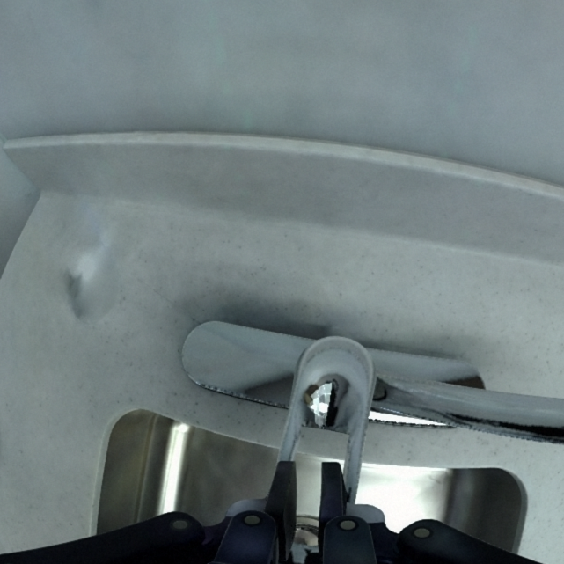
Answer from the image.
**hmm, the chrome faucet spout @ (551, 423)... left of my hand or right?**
Right.

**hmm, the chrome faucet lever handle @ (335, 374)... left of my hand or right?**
Right.

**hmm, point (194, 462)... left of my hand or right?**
Left.

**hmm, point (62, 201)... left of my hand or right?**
Left.

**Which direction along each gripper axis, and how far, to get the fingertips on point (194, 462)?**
Left by 0.160 meters, then down by 0.144 meters, then forward by 0.250 meters.

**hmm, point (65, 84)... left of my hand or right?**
Left.

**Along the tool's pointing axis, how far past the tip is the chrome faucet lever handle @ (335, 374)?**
About 0.045 meters.

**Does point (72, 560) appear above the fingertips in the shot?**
No.

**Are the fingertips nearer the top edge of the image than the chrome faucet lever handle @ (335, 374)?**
No.

